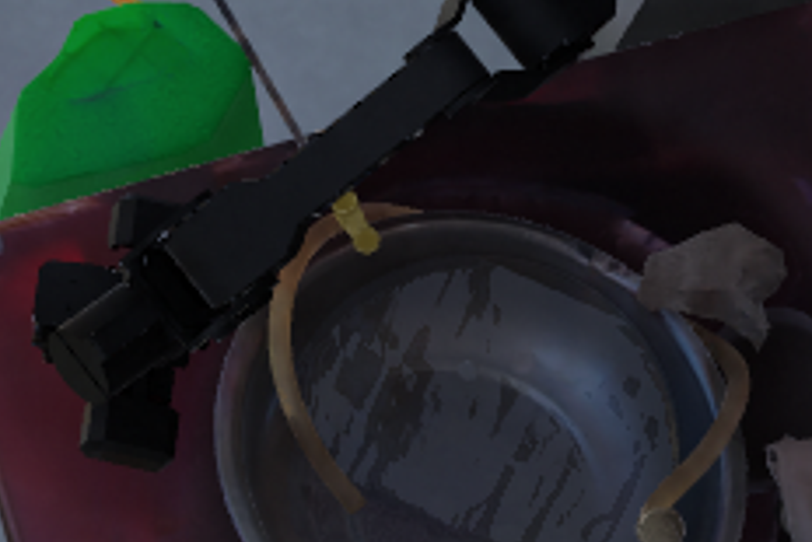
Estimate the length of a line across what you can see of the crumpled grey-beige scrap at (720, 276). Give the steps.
Real size ≈ 8.8 cm
Edge pixels: (655, 253), (769, 294)
Size in pixels = sqrt((769 - 655)^2 + (294 - 253)^2) = 121 px
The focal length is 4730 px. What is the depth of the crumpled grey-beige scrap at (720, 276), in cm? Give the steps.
Depth = focal length * real size / size in pixels = 4730 * 8.8 / 121 = 344.0 cm
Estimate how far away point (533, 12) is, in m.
3.016
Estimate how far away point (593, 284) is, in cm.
332.5
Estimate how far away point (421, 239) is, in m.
3.322
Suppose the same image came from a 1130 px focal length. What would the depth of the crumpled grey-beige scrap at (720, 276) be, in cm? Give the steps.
Depth = focal length * real size / size in pixels = 1130 * 8.8 / 121 = 82.2 cm
